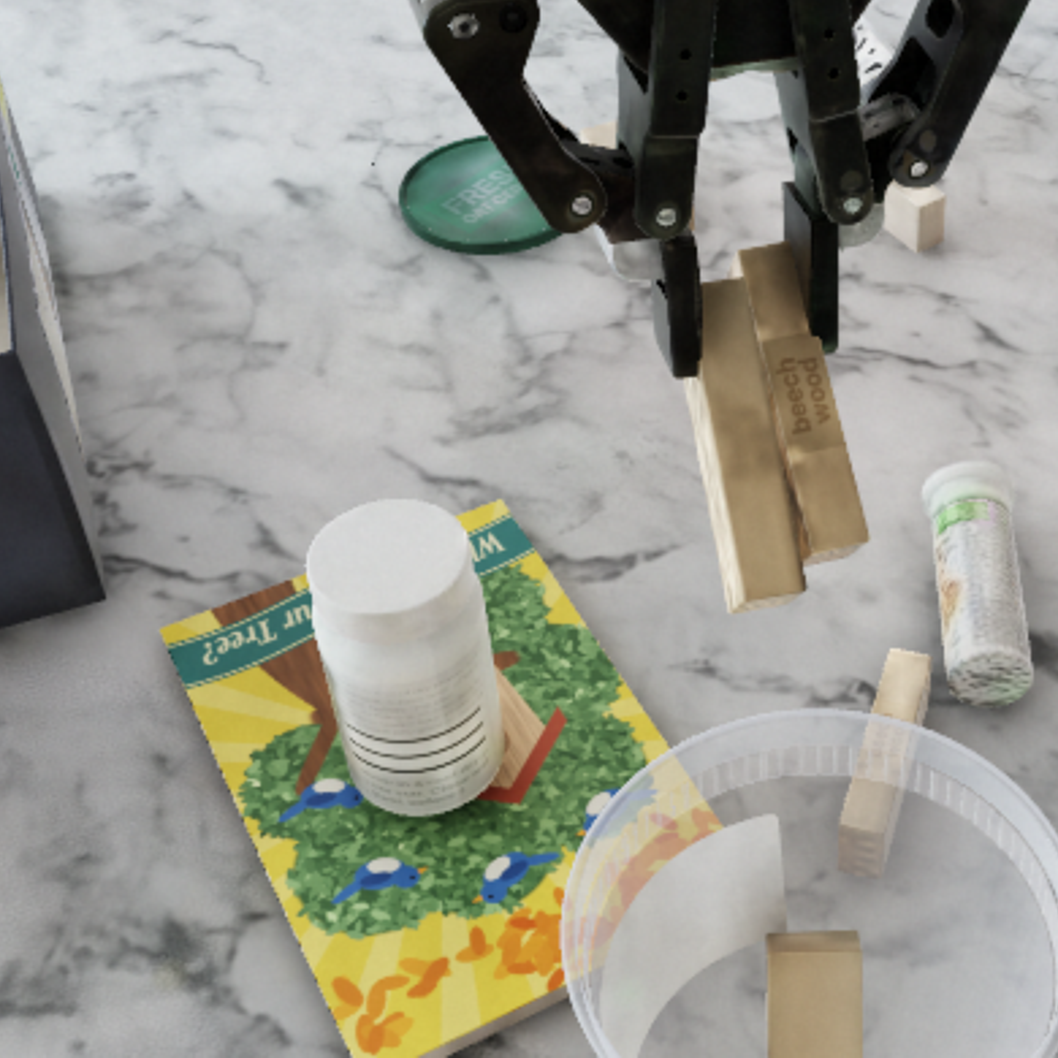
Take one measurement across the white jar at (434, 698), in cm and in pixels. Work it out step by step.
Real span ≈ 4.8 cm
Opposite edges: (336, 716), (496, 687)
Apparent span = √((496 - 336)² + (716 - 687)²) = 163 px
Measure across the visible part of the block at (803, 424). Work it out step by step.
Real span ≈ 7.6 cm
Opposite edges: (755, 247), (840, 558)
Apparent span = √((840 - 755)² + (558 - 247)²) = 322 px
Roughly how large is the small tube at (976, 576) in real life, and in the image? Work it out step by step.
Real span ≈ 7.6 cm
Opposite edges: (967, 499), (993, 705)
Apparent span = √((993 - 967)² + (705 - 499)²) = 208 px
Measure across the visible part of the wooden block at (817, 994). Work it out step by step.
Real span ≈ 2.5 cm
Opposite edges: (767, 994), (862, 994)
Apparent span = 862 - 767 = 95 px
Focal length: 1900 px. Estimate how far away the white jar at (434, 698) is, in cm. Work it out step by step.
Distance = focal length · real span / apparent span = 1900 · 4.8 / 163 = 56.0 cm
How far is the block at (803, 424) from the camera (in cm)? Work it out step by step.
Distance = focal length · real span / apparent span = 1900 · 7.6 / 322 = 44.8 cm
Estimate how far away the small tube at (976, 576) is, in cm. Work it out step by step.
Distance = focal length · real span / apparent span = 1900 · 7.6 / 208 = 69.4 cm
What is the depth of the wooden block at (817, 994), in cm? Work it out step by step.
Distance = focal length · real span / apparent span = 1900 · 2.5 / 95 = 50.0 cm
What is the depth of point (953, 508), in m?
0.673
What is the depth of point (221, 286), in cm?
80.7
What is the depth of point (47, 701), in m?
0.643
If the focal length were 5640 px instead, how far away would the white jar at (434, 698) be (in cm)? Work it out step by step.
Distance = focal length · real span / apparent span = 5640 · 4.8 / 163 = 166.1 cm
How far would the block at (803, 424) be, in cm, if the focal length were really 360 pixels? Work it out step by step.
Distance = focal length · real span / apparent span = 360 · 7.6 / 322 = 8.5 cm
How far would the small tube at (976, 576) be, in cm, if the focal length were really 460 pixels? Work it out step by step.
Distance = focal length · real span / apparent span = 460 · 7.6 / 208 = 16.8 cm
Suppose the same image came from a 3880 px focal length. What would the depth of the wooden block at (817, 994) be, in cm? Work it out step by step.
Distance = focal length · real span / apparent span = 3880 · 2.5 / 95 = 102.1 cm
